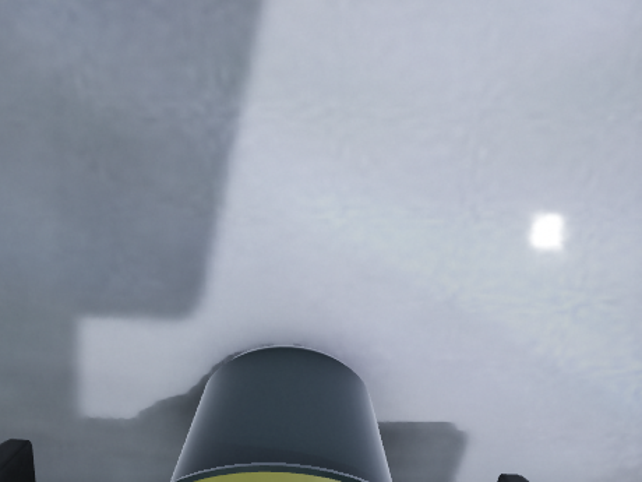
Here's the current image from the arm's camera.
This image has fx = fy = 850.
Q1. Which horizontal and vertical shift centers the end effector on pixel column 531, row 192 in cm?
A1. Right: 3.2 centimeters, then up: 4.1 centimeters

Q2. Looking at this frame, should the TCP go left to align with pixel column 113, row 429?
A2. Yes

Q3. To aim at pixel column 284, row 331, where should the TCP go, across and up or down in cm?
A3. Right: 0.2 centimeters, then up: 1.7 centimeters

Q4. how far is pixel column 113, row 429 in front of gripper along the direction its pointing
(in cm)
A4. 1.9 centimeters

